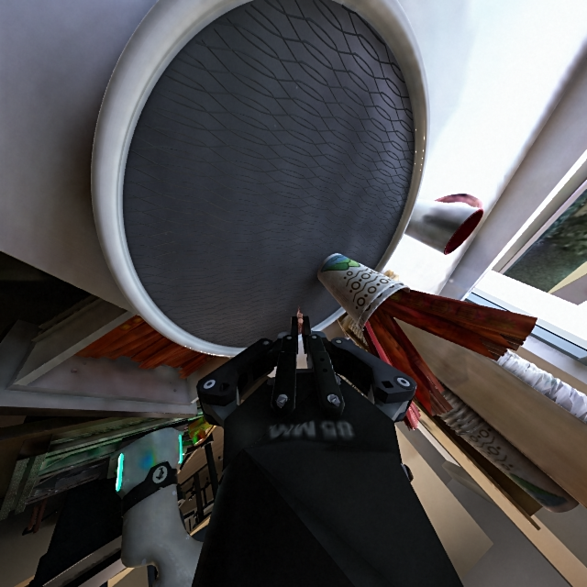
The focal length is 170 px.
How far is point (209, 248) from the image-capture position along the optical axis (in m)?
0.185

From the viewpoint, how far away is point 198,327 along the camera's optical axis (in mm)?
243

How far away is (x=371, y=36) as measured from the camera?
0.150 metres

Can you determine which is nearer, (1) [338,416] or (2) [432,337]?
(1) [338,416]

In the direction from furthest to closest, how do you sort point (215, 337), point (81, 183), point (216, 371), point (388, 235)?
point (388, 235) → point (215, 337) → point (81, 183) → point (216, 371)

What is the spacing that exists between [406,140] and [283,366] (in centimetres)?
32.7

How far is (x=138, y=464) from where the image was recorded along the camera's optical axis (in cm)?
47.3

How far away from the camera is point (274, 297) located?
0.942 feet

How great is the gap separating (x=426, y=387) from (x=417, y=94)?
0.344 m

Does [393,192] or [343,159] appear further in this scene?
[393,192]

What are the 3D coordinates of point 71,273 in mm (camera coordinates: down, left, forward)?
(-18, 205, 160)

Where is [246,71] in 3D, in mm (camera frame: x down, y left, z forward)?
(-161, 34, 125)

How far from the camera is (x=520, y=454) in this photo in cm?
27.5

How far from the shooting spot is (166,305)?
199mm

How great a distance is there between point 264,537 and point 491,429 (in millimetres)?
465

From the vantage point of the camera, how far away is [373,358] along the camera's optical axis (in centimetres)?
11.8

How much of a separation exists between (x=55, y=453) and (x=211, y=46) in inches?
30.30

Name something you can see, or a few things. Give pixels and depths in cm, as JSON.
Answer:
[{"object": "white mug", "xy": [448, 219], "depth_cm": 31.0}, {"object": "coffee cup", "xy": [365, 282], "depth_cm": 23.2}]
